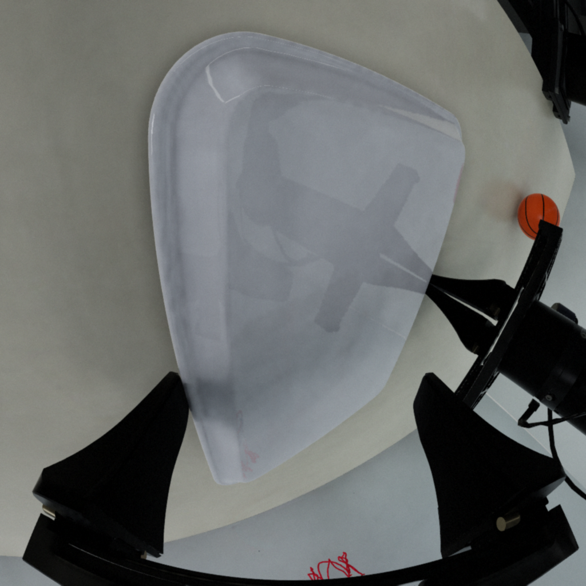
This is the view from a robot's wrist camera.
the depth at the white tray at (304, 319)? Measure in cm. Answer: 11.5 cm
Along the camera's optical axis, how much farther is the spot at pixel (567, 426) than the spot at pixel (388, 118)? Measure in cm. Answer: 39.4 cm
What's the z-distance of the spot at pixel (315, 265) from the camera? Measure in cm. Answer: 10.3 cm
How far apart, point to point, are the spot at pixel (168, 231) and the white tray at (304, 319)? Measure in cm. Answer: 6.4 cm
